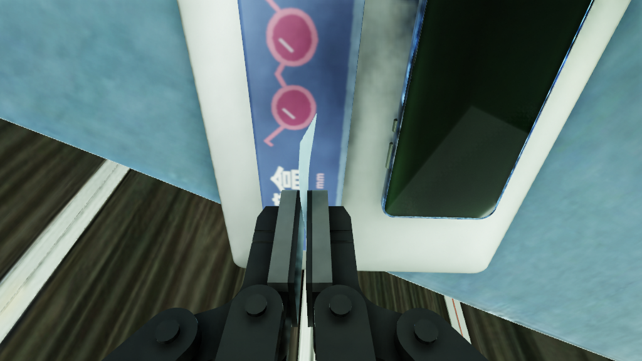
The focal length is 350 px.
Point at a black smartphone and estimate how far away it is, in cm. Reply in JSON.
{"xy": [491, 46], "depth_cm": 16.3}
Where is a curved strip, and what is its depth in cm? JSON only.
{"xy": [303, 150], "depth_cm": 9.3}
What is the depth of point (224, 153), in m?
0.214
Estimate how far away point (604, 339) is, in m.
0.374
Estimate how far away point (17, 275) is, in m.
0.492
